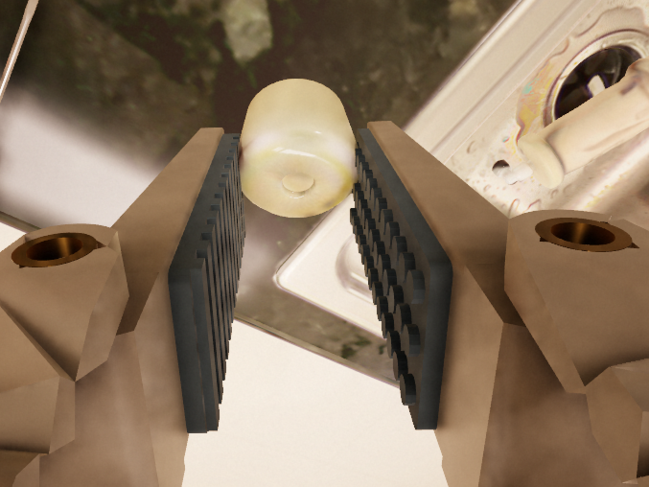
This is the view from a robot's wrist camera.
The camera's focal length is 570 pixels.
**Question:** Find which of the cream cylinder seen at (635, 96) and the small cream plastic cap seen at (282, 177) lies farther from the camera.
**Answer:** The cream cylinder

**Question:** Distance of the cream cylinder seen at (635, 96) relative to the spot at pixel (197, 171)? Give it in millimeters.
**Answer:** About 527mm

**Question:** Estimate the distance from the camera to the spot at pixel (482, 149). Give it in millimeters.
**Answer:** About 552mm

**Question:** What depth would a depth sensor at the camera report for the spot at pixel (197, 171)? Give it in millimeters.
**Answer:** About 75mm

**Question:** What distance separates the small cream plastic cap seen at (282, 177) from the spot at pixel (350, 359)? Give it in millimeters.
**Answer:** About 332mm

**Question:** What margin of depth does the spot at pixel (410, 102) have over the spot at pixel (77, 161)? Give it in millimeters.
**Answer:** About 41mm

